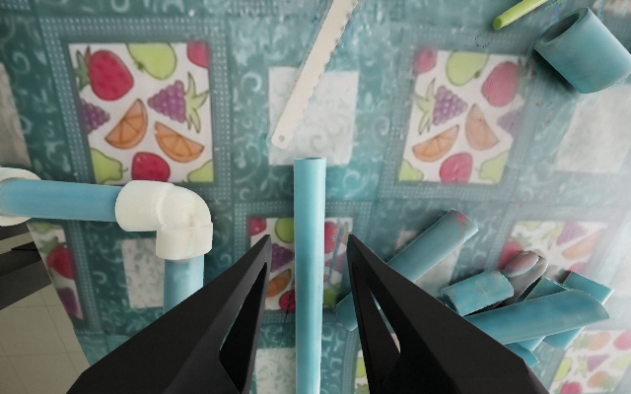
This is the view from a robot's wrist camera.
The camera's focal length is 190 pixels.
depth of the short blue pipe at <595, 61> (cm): 10.7
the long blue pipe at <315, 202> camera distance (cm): 11.8
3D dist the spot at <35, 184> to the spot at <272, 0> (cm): 16.4
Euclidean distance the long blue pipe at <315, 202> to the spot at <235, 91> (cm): 8.8
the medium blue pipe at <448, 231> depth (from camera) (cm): 13.0
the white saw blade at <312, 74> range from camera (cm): 11.8
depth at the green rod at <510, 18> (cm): 11.0
